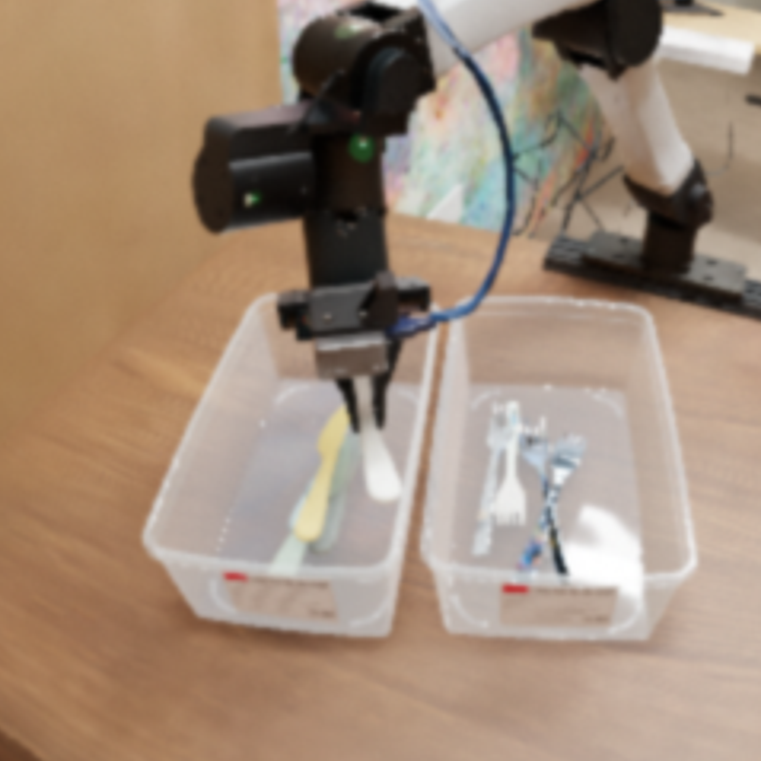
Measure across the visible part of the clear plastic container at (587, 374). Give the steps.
Actual size: about 18.4 cm
Opposite edges: (430, 468), (680, 468)
Size in the image = 680 - 430 = 250 px
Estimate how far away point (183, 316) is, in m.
0.841
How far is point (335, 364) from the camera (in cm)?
42.7
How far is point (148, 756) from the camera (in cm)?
45.0
